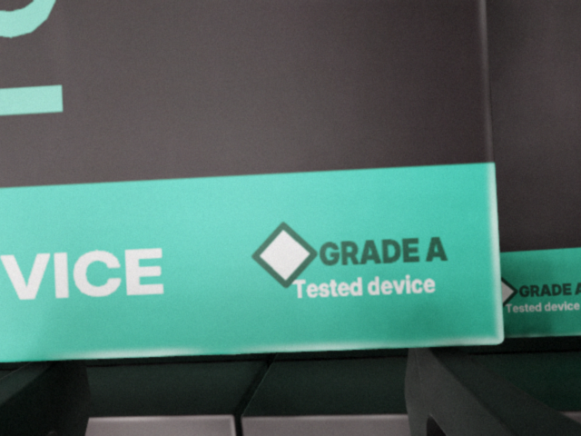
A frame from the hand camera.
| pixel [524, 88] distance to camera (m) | 0.164 |
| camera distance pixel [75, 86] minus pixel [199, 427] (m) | -0.063 |
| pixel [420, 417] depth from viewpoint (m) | 0.092 |
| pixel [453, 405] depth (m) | 0.076 |
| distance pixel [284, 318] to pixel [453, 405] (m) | 0.025 |
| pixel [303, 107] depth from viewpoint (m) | 0.083 |
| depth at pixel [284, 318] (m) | 0.083 |
